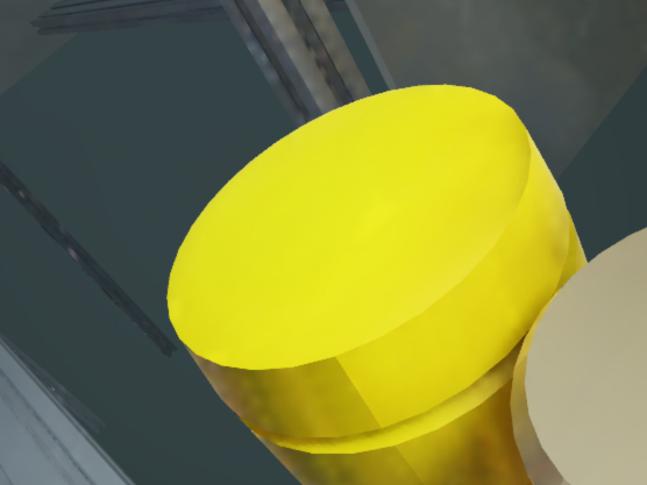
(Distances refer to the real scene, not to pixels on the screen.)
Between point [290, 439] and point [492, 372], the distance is 40 mm.
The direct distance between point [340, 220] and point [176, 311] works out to 38 mm.
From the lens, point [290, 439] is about 132 mm away.
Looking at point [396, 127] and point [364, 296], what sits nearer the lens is point [364, 296].
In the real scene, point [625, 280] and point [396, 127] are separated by 57 mm, point to point.
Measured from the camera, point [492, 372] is 121 mm away.
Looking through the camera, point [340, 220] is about 129 mm away.
